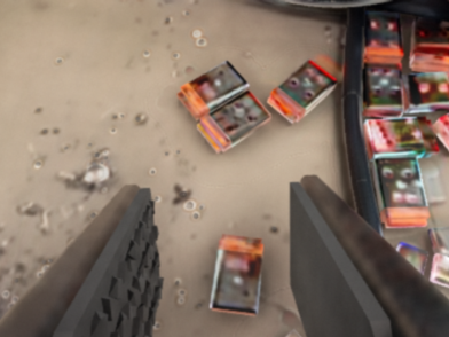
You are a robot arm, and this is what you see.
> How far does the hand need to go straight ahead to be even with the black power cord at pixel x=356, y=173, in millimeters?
26 millimeters
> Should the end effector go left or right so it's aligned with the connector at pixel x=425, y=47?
right
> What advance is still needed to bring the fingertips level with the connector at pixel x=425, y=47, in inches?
2.1 inches
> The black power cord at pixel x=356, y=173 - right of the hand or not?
yes
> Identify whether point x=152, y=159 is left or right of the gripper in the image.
left
